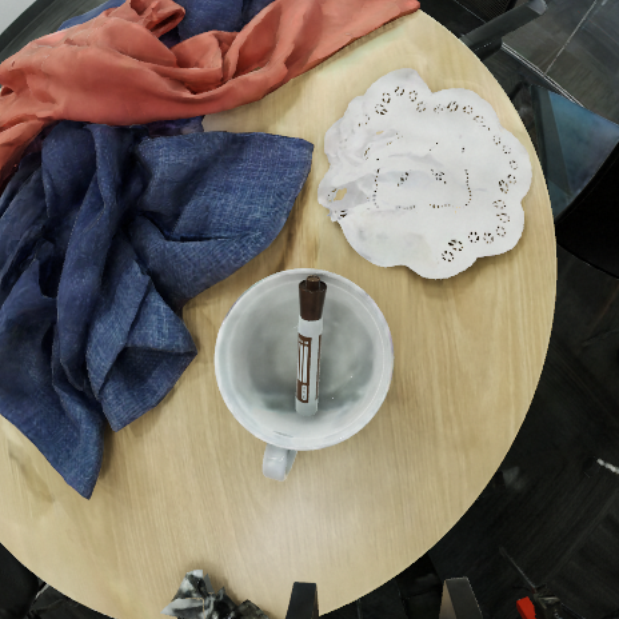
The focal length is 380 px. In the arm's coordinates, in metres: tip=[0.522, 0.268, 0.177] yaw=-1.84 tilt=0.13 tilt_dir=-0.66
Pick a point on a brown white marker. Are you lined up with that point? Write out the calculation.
Brown white marker: pixel (308, 356)
Going straight down, the gripper lands at: (354, 452)
Error right in the image ~ -0.035 m
Error up in the image ~ 0.084 m
Image right, in the arm's axes = (cos(yaw), sin(yaw)) = (cos(-1.84), sin(-1.84)) = (-0.266, -0.964)
Image up, in the arm's axes = (-sin(yaw), cos(yaw)) = (0.964, -0.266)
Move = error right * image right + error up * image up = -0.035 * (-0.266, -0.964) + 0.084 * (0.964, -0.266) = (0.090, 0.011) m
Target = tip + move = (0.522, 0.268) + (0.090, 0.011) = (0.612, 0.279) m
Distance to move = sqrt(0.090**2 + 0.011**2) = 0.091 m
Lined up (within 0.02 m)? 0.091 >= 0.02, so no
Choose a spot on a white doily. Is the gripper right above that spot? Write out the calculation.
White doily: pixel (412, 248)
Going straight down, the gripper lands at: (354, 452)
Error right in the image ~ 0.053 m
Error up in the image ~ 0.183 m
Image right, in the arm's axes = (cos(yaw), sin(yaw)) = (cos(-1.84), sin(-1.84)) = (-0.266, -0.964)
Image up, in the arm's axes = (-sin(yaw), cos(yaw)) = (0.964, -0.266)
Move = error right * image right + error up * image up = 0.053 * (-0.266, -0.964) + 0.183 * (0.964, -0.266) = (0.162, -0.100) m
Target = tip + move = (0.522, 0.268) + (0.162, -0.100) = (0.684, 0.168) m
Distance to move = sqrt(0.162**2 + (-0.100)**2) = 0.190 m
Lined up (within 0.02 m)? 0.190 >= 0.02, so no
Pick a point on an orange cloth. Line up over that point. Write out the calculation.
Orange cloth: pixel (174, 86)
Going straight down, the gripper lands at: (354, 452)
Error right in the image ~ -0.173 m
Error up in the image ~ 0.333 m
Image right, in the arm's axes = (cos(yaw), sin(yaw)) = (cos(-1.84), sin(-1.84)) = (-0.266, -0.964)
Image up, in the arm's axes = (-sin(yaw), cos(yaw)) = (0.964, -0.266)
Move = error right * image right + error up * image up = -0.173 * (-0.266, -0.964) + 0.333 * (0.964, -0.266) = (0.367, 0.078) m
Target = tip + move = (0.522, 0.268) + (0.367, 0.078) = (0.889, 0.346) m
Distance to move = sqrt(0.367**2 + 0.078**2) = 0.375 m
Already lined up (within 0.02 m)? 0.375 >= 0.02, so no
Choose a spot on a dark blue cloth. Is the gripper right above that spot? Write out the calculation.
Dark blue cloth: pixel (87, 239)
Going straight down, the gripper lands at: (354, 452)
Error right in the image ~ -0.230 m
Error up in the image ~ 0.180 m
Image right, in the arm's axes = (cos(yaw), sin(yaw)) = (cos(-1.84), sin(-1.84)) = (-0.266, -0.964)
Image up, in the arm's axes = (-sin(yaw), cos(yaw)) = (0.964, -0.266)
Move = error right * image right + error up * image up = -0.230 * (-0.266, -0.964) + 0.180 * (0.964, -0.266) = (0.235, 0.174) m
Target = tip + move = (0.522, 0.268) + (0.235, 0.174) = (0.757, 0.442) m
Distance to move = sqrt(0.235**2 + 0.174**2) = 0.292 m
Lined up (within 0.02 m)? 0.292 >= 0.02, so no
